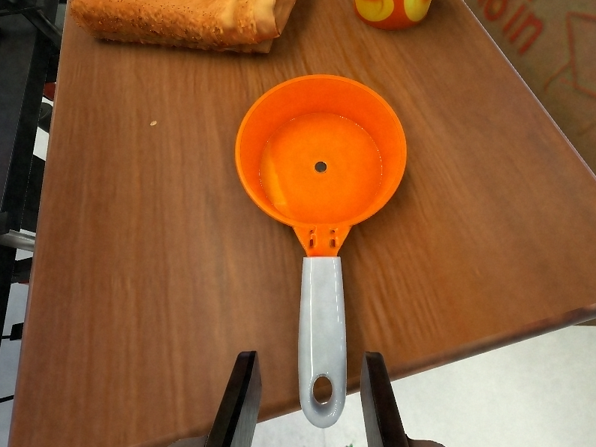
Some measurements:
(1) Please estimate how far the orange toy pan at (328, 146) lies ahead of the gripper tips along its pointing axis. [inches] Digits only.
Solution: 3.7
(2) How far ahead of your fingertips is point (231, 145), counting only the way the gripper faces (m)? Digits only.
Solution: 0.108
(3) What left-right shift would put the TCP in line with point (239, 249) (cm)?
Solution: left by 4.3
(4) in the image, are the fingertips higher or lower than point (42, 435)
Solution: Higher
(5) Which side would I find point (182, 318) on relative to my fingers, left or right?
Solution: left
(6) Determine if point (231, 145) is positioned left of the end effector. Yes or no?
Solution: Yes
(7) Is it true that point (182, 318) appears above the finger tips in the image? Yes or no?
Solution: Yes
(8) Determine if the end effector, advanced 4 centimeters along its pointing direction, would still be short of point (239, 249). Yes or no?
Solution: Yes
